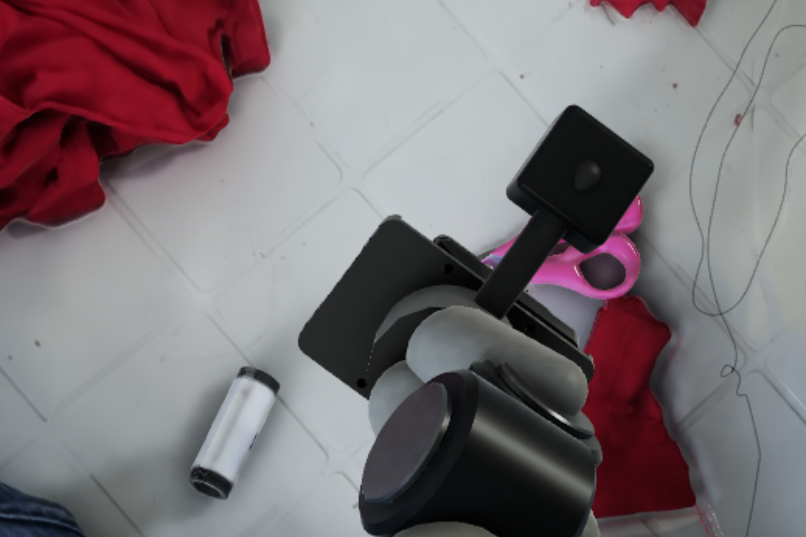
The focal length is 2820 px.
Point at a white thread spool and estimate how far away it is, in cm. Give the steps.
Position in the image: (238, 408)
Endpoints: (204, 495), (263, 371)
Apparent span = sqrt((263 - 204)**2 + (495 - 371)**2) = 137 px
Physical span ~ 6.0 cm
Depth = focal length * physical span / apparent span = 2820 * 6.0 / 137 = 123.5 cm
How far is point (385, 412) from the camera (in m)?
1.035
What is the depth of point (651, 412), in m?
1.306
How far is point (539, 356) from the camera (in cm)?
100.2
